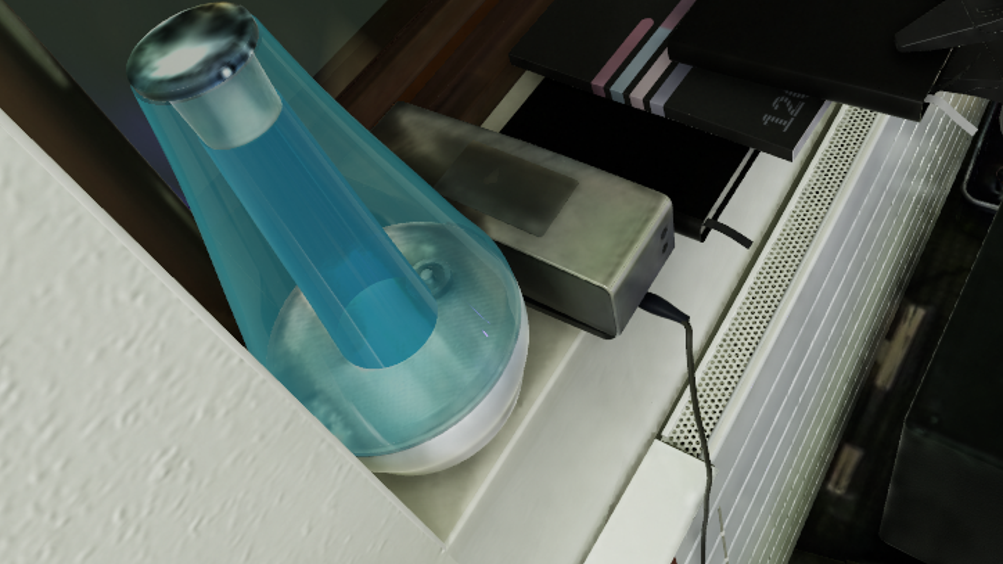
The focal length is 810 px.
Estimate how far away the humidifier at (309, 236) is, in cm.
29.4
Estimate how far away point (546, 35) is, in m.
0.517
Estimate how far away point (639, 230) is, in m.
0.372
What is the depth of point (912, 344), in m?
1.515
